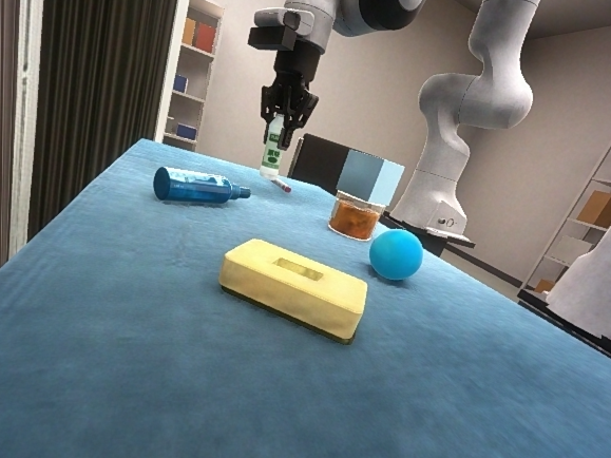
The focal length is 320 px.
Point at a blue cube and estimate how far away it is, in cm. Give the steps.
Position in the image: (380, 182)
Edges: (343, 168), (395, 187)
Size in the image = sqrt((395 - 343)^2 + (187 - 168)^2) = 55 px
Physical size ≈ 9.5 cm
Distance from the camera = focal length * physical size / size in the image = 320 * 9.5 / 55 = 55.3 cm
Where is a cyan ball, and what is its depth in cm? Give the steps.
Position in the image: (393, 253)
Edges: (396, 229), (396, 279)
Size in the image = 279 - 229 = 50 px
Physical size ≈ 6.0 cm
Distance from the camera = focal length * physical size / size in the image = 320 * 6.0 / 50 = 38.4 cm
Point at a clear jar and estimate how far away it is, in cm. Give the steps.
Position in the image: (359, 226)
Edges: (330, 214), (374, 229)
Size in the image = sqrt((374 - 330)^2 + (229 - 214)^2) = 46 px
Physical size ≈ 7.7 cm
Distance from the camera = focal length * physical size / size in the image = 320 * 7.7 / 46 = 53.6 cm
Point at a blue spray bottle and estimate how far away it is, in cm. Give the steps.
Position in the image: (205, 193)
Edges: (153, 182), (240, 191)
Size in the image = sqrt((240 - 153)^2 + (191 - 182)^2) = 87 px
Physical size ≈ 12.8 cm
Distance from the camera = focal length * physical size / size in the image = 320 * 12.8 / 87 = 47.1 cm
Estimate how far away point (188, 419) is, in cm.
13.7
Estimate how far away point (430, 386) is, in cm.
21.2
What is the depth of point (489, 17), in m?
0.71
